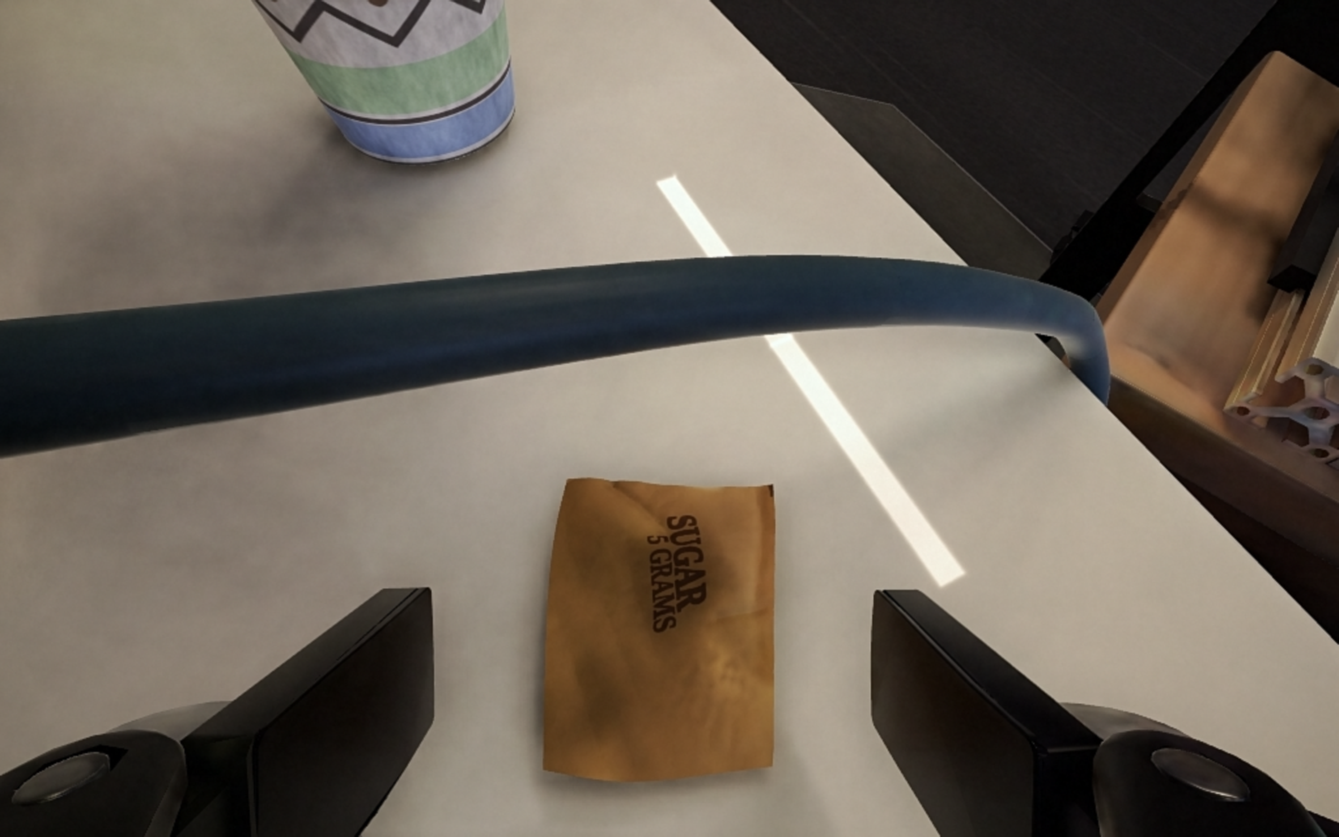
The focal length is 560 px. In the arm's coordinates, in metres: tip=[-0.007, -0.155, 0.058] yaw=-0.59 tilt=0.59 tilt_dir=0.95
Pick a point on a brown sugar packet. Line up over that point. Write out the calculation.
Brown sugar packet: at (615, 644)
Where the gripper would land: (653, 638)
Gap right in the picture ≈ -0.007 m
Gap up in the picture ≈ -0.001 m
Picture right, in the arm's axes = (cos(yaw), sin(yaw)) = (cos(-0.59), sin(-0.59)) = (0.831, -0.556)
Picture up, in the arm's axes = (-sin(yaw), cos(yaw)) = (0.556, 0.831)
Move = gap right · picture right + gap up · picture up = -0.007 · (0.831, -0.556) + (-0.001) · (0.556, 0.831) = (-0.006, 0.003) m
Target = tip + move = (-0.007, -0.155) + (-0.006, 0.003) = (-0.013, -0.152) m
Distance to move = √((-0.006)² + 0.003²) = 0.007 m
Already lined up (within 0.02 m)? 0.007 < 0.02, so yes
